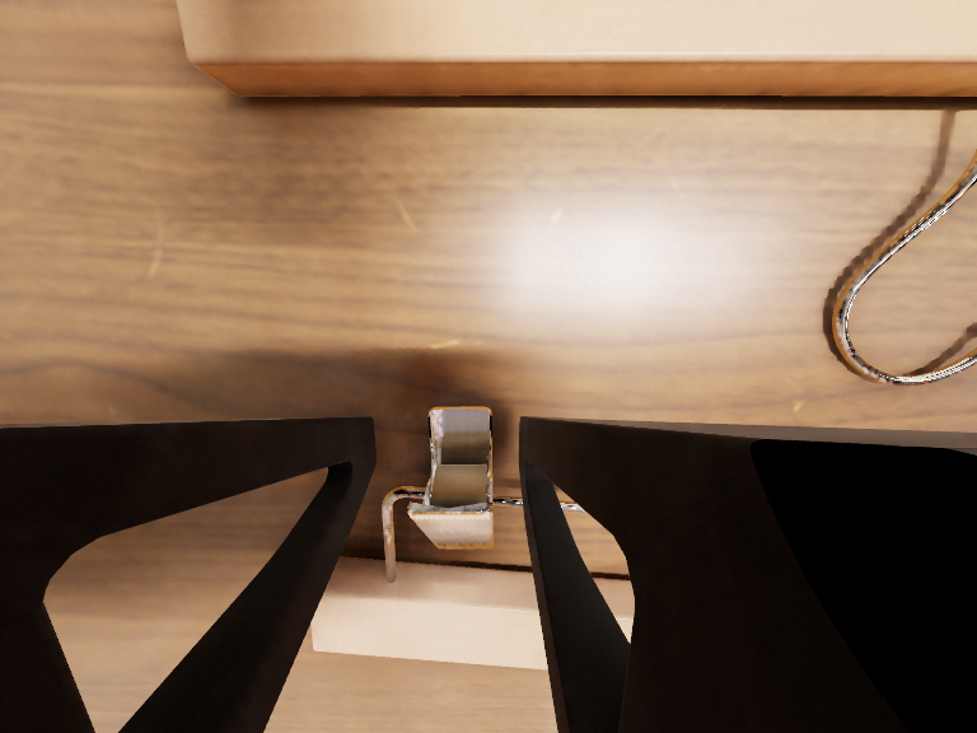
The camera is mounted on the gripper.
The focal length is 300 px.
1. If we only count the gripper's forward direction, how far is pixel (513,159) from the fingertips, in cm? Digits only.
0.9
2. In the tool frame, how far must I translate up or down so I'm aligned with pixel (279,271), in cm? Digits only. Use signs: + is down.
-4.6
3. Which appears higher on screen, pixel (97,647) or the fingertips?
the fingertips
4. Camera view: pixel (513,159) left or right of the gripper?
right
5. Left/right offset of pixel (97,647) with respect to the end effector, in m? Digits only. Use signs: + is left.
+0.142
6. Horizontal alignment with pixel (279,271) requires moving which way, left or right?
left
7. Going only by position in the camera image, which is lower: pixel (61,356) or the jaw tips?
the jaw tips
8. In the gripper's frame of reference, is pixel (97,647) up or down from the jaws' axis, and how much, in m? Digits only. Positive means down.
+0.094
